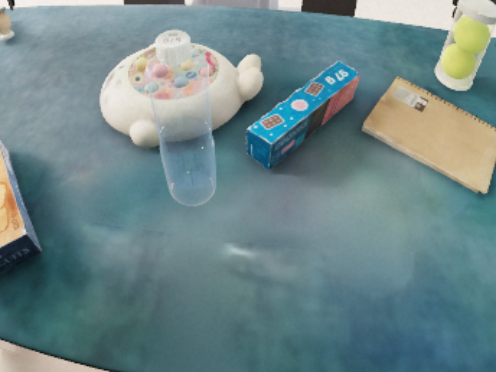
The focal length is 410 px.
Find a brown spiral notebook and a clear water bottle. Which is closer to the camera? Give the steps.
Brown spiral notebook: at (407, 116), depth ≈ 61.2 cm
Clear water bottle: at (179, 150), depth ≈ 43.0 cm
Compare the depths: 43.0 < 61.2
Closer: clear water bottle
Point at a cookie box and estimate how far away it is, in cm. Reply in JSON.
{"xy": [310, 107], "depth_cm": 55.9}
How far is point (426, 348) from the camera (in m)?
0.380
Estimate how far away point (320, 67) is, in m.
0.709
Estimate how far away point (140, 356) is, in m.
0.383
